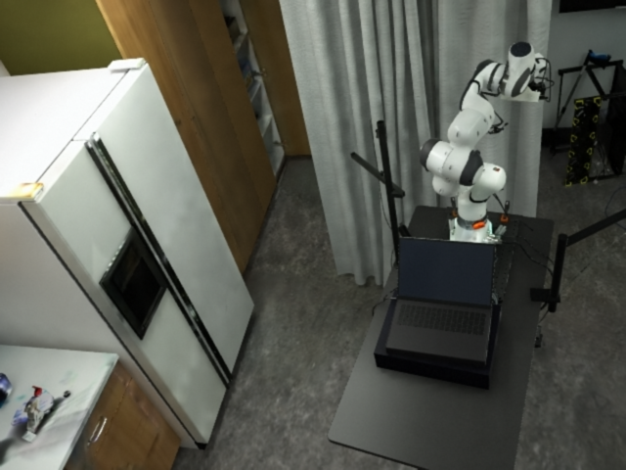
- Determine whether the laptop located at (x=451, y=318) is narrower than 0.1 meters. Yes or no?
- no
- Would you say the laptop located at (x=451, y=318) or the wooden kitchen cabinet is farther from the camera?
- the wooden kitchen cabinet
- How far is the wooden cabinet door located at (x=217, y=133) away from the wooden kitchen cabinet located at (x=120, y=376)?
- roughly 1.45 meters
- Estimate depth: the wooden cabinet door located at (x=217, y=133).
- roughly 3.19 meters
- Roughly how far is the laptop located at (x=451, y=318) from the black box located at (x=459, y=374) in the actual scene?
- roughly 0.20 meters
